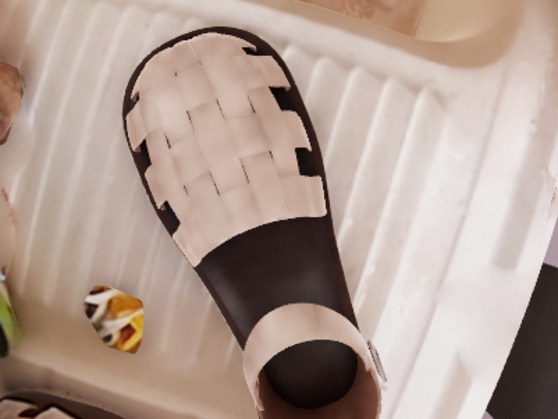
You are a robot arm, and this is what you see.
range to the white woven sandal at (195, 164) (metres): 0.235
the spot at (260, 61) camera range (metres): 0.253
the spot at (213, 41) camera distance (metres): 0.250
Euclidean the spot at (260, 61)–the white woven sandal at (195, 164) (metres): 0.064
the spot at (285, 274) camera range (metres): 0.278
